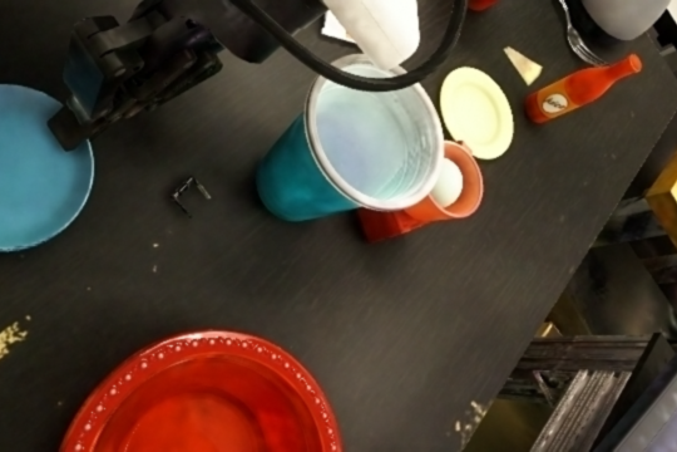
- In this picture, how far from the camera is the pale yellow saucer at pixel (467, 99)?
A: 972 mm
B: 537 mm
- B
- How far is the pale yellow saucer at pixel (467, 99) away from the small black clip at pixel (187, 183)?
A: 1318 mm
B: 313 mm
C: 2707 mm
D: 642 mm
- B
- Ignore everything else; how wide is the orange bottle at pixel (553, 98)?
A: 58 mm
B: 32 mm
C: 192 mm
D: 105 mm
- B
